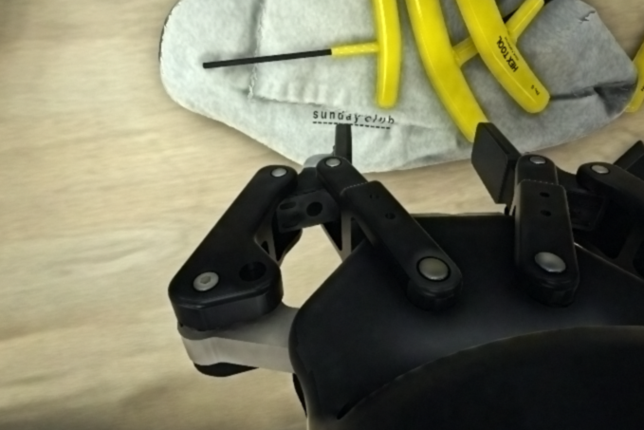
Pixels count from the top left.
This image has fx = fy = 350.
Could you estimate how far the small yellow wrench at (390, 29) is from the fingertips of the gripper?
8.1 cm
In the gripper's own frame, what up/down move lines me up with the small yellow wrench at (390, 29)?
3.8 cm up
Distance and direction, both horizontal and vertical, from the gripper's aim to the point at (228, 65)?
10.1 cm left, 2.0 cm up
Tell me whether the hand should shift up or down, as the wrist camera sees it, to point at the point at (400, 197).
Down
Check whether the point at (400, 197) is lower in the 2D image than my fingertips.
Yes
